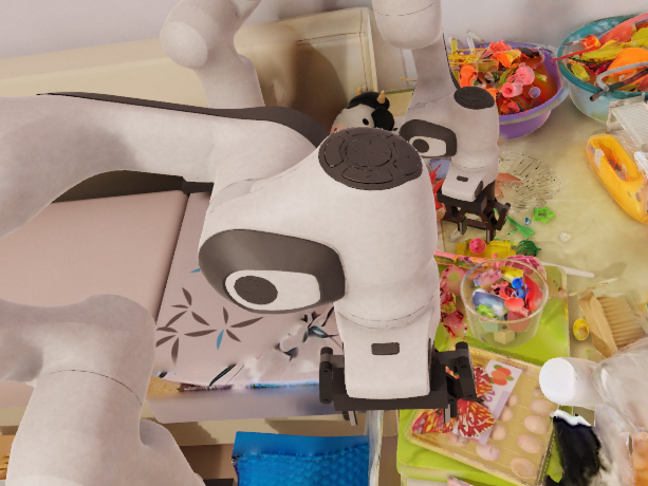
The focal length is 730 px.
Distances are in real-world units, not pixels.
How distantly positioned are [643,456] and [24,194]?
36.45 inches

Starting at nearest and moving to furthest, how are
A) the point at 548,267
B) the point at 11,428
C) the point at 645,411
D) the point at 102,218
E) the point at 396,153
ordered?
the point at 396,153 → the point at 645,411 → the point at 548,267 → the point at 11,428 → the point at 102,218

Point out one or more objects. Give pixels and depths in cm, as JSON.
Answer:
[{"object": "egg box", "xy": [525, 412], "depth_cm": 118.9}]

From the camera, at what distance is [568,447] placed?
1.131 m

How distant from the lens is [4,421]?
6.004 ft

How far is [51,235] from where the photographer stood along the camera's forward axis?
6.617 feet

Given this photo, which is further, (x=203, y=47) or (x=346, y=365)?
(x=203, y=47)

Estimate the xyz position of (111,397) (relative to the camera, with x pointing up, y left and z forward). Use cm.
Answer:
(-15.1, 20.7, 71.1)

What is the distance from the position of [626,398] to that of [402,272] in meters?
0.735

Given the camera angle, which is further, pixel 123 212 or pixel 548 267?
pixel 123 212

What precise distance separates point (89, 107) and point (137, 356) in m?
0.296

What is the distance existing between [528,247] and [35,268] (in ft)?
4.116

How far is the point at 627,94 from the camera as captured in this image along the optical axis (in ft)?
5.444

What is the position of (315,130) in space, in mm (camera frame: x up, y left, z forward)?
(92, 7, 600)

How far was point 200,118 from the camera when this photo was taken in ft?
1.955

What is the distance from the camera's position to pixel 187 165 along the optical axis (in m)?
0.614

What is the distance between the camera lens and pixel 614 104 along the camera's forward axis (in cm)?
164.6

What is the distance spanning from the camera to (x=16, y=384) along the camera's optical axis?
170.3 cm
